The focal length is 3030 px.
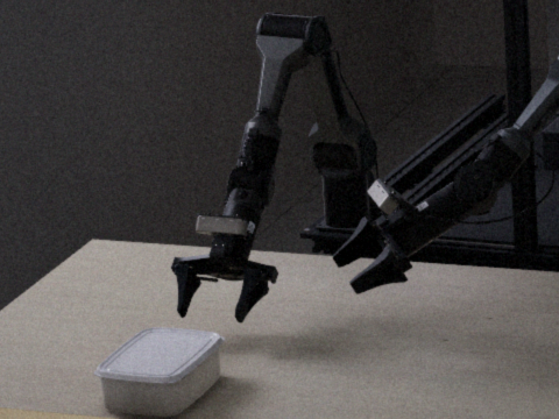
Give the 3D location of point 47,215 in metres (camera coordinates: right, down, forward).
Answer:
(-0.484, 0.013, 6.328)

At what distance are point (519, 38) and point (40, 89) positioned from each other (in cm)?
175.1

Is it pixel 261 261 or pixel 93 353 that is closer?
pixel 93 353

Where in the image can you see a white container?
[160,402]

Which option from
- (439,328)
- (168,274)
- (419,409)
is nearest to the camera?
(419,409)

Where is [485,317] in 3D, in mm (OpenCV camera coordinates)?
(309, 162, 4562)

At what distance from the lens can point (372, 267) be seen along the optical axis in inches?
172.29

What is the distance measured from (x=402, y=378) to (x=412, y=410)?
12.0cm

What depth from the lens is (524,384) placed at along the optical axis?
4.30 m

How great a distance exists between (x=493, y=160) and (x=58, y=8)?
6.812ft

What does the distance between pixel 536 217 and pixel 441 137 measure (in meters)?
0.56

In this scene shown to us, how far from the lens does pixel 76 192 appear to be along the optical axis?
21.160 ft

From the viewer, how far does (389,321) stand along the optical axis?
4570 mm

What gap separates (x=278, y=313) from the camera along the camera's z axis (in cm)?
463.6

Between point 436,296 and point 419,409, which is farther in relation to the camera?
point 436,296

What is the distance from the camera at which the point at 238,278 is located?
4.55 meters

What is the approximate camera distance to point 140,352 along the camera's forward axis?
4.35 metres

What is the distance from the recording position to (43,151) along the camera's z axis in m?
6.29
